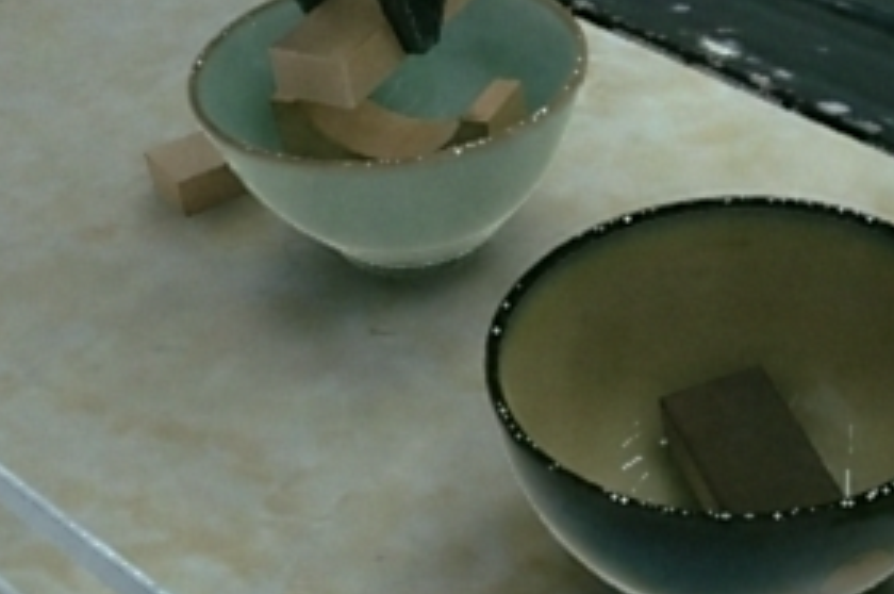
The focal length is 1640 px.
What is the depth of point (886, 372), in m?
0.440
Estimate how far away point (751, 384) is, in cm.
43.9
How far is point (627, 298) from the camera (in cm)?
44.3
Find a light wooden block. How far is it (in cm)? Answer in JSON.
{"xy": [327, 43], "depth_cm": 46.9}
